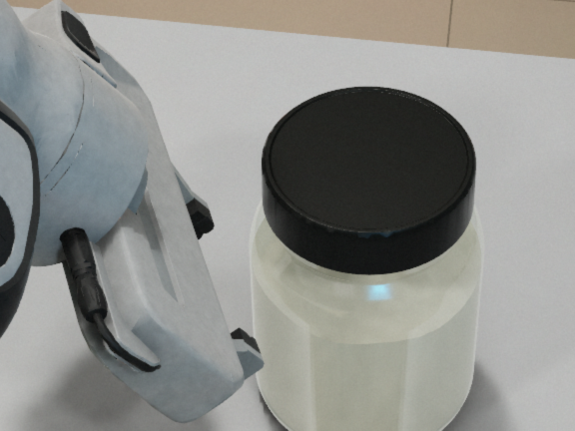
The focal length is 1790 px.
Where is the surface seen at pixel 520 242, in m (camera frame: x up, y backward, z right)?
(-0.016, -1.017, 0.133)

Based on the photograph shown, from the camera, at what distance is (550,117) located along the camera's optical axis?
3.572 ft

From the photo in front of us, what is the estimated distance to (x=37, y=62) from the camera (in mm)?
729

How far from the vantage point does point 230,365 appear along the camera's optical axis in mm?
774

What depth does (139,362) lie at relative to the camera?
737mm

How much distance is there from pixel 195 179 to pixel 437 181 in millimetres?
265

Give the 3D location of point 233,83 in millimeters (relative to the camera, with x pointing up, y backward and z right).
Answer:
(83, -1114, -34)

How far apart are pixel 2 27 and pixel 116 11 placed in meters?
1.642

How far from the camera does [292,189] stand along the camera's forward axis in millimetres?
821

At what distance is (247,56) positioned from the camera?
1.132 meters

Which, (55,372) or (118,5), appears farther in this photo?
(118,5)

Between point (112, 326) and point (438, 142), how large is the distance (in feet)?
0.646

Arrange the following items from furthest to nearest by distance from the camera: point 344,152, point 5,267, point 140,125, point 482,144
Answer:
point 482,144, point 344,152, point 140,125, point 5,267

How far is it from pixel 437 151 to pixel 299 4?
152.4 centimetres

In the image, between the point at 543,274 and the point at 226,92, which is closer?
the point at 543,274

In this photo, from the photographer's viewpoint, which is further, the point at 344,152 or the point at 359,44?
the point at 359,44

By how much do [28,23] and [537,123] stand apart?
37.8cm

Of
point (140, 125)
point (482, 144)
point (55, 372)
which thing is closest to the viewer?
point (140, 125)

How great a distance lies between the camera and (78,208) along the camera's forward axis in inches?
29.53

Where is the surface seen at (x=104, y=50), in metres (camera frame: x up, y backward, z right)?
(0.080, -0.867, -0.089)

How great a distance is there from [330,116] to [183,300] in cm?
13.4

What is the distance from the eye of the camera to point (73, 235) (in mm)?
753

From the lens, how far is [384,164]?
0.831 metres
